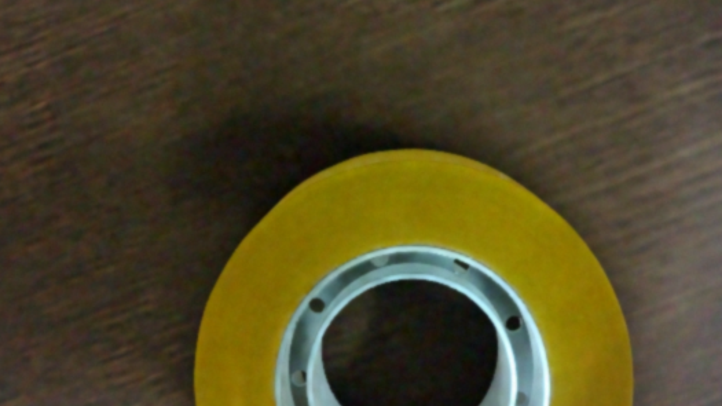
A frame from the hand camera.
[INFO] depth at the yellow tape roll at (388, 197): 10.0cm
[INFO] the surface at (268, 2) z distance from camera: 11.7cm
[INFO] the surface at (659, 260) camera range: 12.0cm
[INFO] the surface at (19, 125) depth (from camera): 12.1cm
